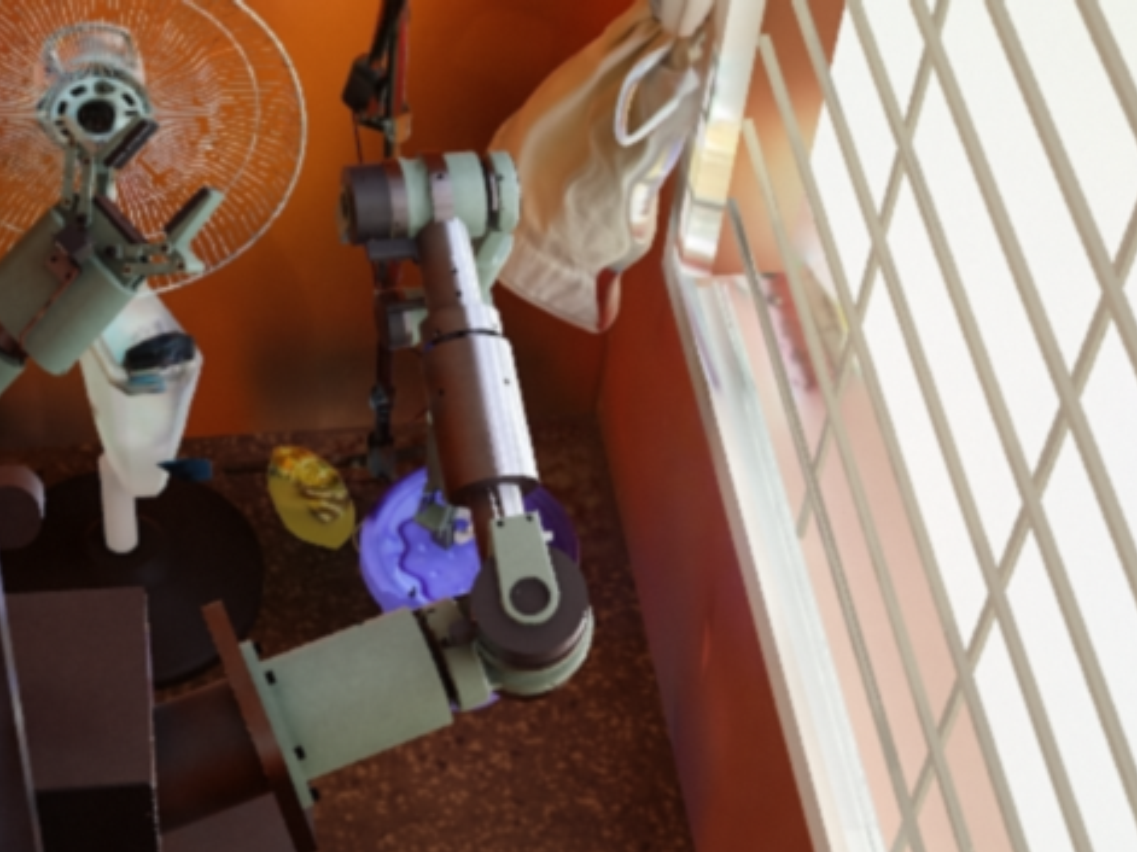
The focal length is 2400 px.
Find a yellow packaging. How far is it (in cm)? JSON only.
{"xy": [312, 495], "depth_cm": 269.8}
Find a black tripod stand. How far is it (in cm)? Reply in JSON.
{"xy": [372, 85], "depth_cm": 226.3}
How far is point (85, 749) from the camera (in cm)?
161.0
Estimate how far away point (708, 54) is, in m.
2.267
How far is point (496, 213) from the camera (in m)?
1.947
